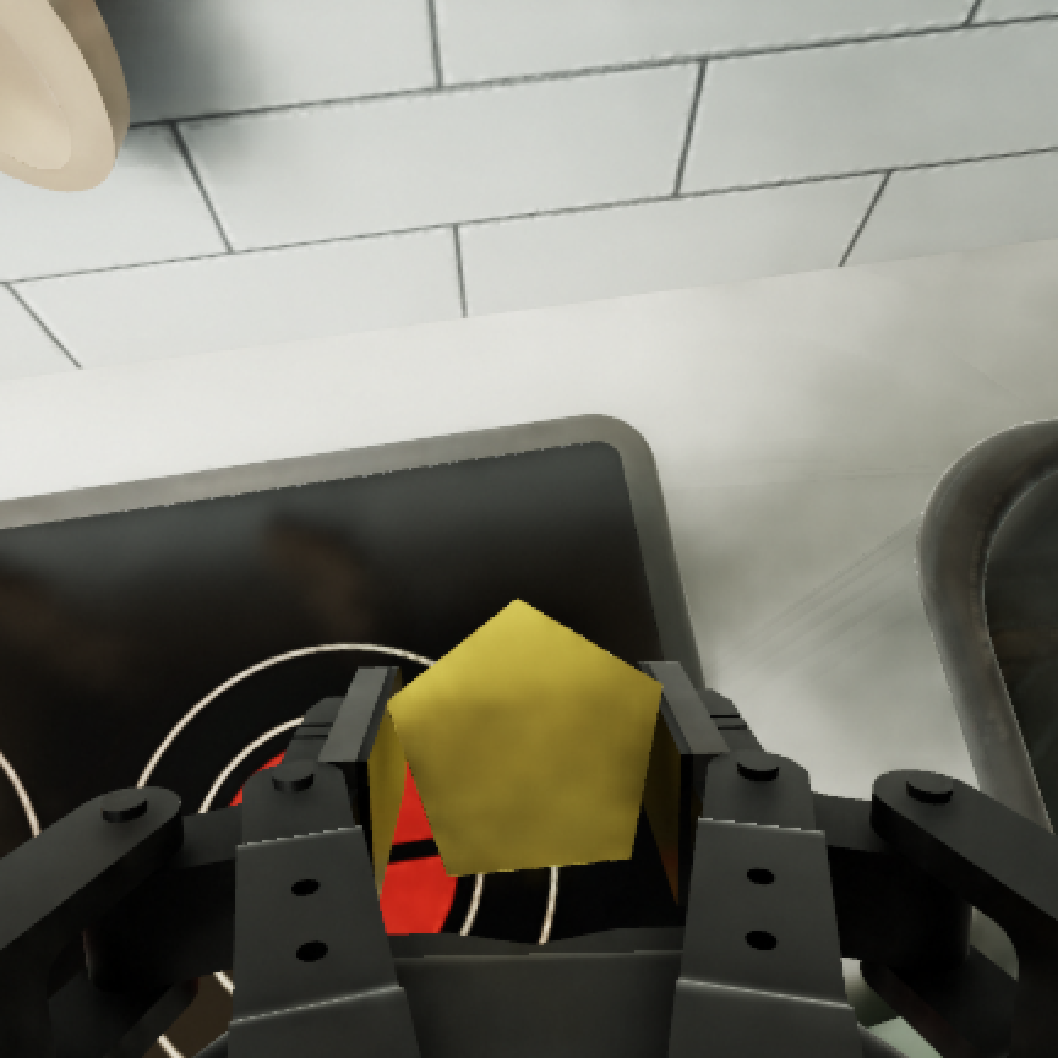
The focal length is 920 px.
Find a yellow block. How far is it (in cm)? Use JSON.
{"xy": [498, 709], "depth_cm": 13.1}
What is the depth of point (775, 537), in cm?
21.5
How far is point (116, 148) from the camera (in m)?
0.137
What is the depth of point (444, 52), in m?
0.161
